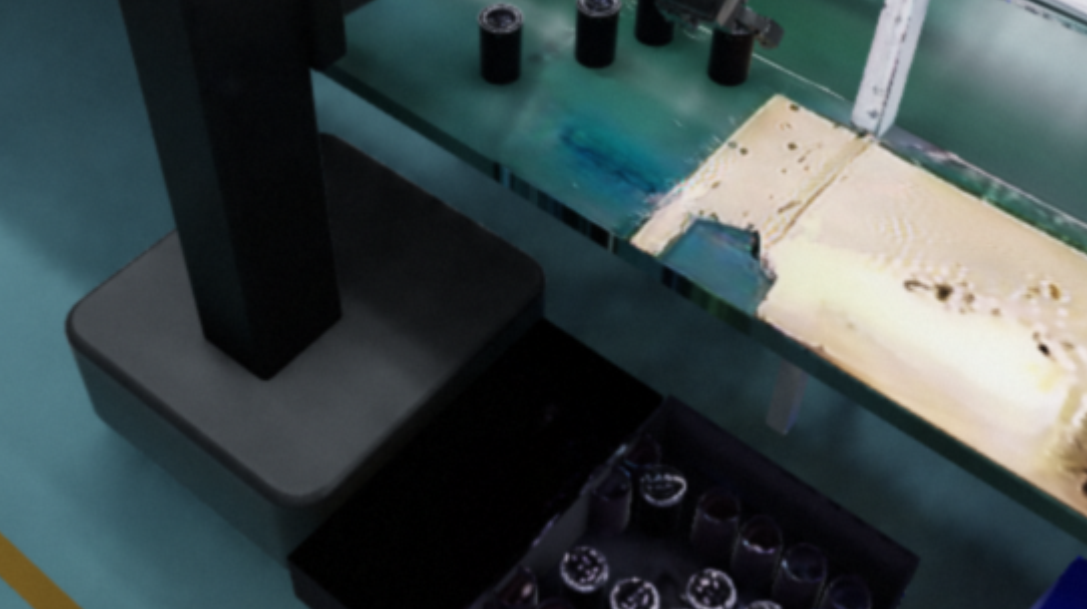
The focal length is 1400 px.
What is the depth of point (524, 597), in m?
1.844
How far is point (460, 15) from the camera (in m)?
2.094
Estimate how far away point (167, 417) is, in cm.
214.3
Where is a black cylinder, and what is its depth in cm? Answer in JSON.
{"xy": [510, 25], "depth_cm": 193.0}
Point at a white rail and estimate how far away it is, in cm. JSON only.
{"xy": [1071, 11], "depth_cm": 211.2}
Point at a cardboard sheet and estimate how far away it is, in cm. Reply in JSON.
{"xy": [1039, 343], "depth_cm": 169.5}
